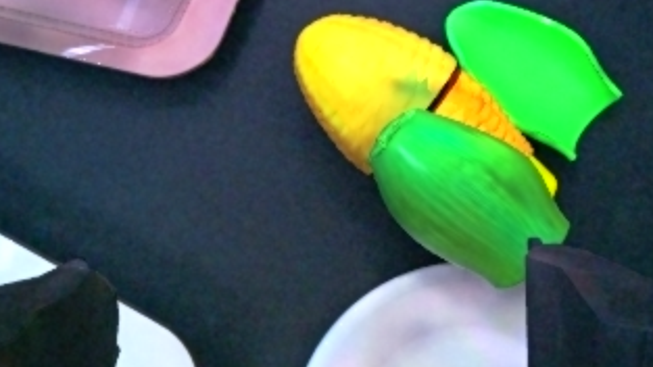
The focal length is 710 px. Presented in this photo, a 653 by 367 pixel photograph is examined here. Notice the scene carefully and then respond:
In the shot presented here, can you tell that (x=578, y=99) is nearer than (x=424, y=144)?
No

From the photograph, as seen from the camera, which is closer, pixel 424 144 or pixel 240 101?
pixel 424 144

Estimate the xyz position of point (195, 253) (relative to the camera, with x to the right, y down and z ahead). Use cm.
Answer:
(-3.8, 2.0, 20.8)

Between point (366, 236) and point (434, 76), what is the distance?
5.6 centimetres

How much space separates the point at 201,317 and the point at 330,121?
0.228 ft

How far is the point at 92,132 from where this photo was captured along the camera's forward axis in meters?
0.210

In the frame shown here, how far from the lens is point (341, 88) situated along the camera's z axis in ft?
0.584

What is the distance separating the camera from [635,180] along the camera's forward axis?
21.5cm

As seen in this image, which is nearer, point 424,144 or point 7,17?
point 424,144

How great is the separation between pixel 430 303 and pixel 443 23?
0.085 metres

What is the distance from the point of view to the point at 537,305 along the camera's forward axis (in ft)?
0.243

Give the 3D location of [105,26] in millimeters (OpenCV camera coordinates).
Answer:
(-65, -46, 210)

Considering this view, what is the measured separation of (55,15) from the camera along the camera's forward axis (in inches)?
8.27

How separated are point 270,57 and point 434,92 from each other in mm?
61

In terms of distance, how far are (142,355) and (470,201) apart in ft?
0.284

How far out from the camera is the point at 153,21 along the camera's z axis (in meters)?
0.211

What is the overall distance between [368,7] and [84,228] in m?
0.107

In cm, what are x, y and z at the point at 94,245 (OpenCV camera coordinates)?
(-6.7, 1.8, 20.7)

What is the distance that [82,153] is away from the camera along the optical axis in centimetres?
20.9

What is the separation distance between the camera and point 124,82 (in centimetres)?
21.2

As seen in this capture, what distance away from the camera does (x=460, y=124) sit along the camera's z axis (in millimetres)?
173
